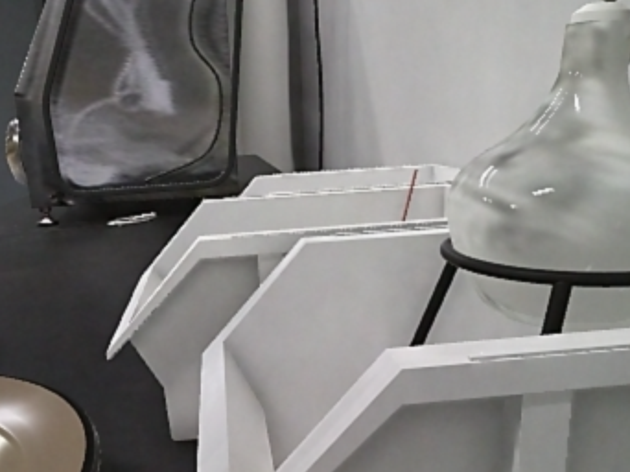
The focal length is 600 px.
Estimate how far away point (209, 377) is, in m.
0.263
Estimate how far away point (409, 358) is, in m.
0.140
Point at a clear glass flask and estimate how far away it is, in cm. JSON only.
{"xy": [614, 205], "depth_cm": 17.1}
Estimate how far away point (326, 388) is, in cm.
29.4
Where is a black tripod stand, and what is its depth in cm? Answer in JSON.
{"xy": [610, 279], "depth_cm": 17.4}
